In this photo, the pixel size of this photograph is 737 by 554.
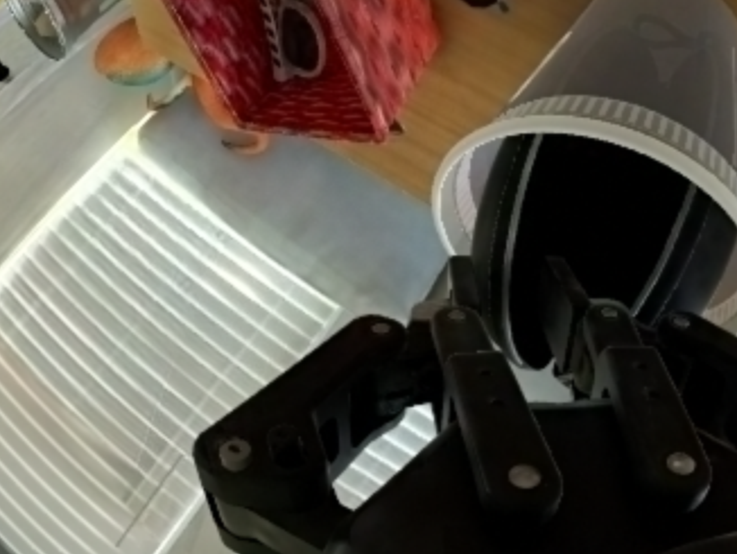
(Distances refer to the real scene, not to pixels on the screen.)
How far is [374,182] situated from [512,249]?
45.54 inches

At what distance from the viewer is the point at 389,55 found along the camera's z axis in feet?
0.797

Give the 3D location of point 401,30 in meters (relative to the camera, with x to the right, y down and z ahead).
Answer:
(0.016, -0.126, 0.244)

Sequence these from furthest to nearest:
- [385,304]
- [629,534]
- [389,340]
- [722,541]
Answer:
[385,304]
[389,340]
[629,534]
[722,541]

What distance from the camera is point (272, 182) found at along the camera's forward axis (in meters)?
1.259

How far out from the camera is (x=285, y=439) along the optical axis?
3.08 inches

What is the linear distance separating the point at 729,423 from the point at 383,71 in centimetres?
21.1

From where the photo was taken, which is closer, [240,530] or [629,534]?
[629,534]

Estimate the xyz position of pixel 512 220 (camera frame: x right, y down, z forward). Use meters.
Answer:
(0.045, -0.017, 0.158)

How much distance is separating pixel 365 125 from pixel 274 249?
102.3cm

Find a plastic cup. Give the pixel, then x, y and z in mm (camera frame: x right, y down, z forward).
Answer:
[686, 107], at (87, -44, 117)

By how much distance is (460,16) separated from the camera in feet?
0.862

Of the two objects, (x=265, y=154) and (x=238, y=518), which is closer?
(x=238, y=518)

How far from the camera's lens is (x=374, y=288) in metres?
1.249

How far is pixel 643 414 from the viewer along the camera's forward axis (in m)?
0.079

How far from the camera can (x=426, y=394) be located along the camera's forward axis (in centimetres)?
12.4

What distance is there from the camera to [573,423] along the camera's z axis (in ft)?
0.292
